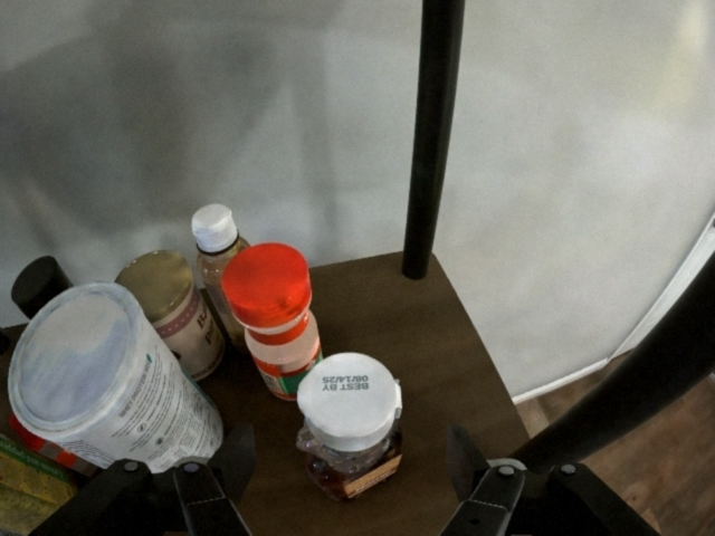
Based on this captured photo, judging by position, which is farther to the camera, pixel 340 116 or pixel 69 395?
pixel 340 116

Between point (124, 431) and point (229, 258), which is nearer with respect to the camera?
point (124, 431)

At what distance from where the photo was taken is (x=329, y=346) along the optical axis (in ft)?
1.04

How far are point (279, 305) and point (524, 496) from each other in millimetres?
147

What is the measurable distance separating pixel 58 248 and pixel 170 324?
1.083ft

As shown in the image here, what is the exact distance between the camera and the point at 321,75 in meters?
0.34

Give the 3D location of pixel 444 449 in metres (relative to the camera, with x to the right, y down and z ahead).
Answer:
(0.068, 0.142, 0.250)

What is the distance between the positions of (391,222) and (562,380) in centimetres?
129.5

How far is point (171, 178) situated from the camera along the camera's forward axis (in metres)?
0.37

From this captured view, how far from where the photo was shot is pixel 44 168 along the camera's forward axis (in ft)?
0.99

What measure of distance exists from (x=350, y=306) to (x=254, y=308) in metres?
0.17

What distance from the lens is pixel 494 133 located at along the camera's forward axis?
43.6 cm

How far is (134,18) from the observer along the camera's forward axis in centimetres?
23.8

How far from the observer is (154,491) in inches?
3.02

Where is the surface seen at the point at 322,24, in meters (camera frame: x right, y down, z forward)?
(-0.035, -0.244, 0.298)

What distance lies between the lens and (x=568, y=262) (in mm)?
699

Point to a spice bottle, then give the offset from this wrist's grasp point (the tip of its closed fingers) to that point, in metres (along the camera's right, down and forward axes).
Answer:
(295, 357), offset (-0.038, -0.013, 0.089)

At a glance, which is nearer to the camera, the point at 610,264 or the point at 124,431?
the point at 124,431
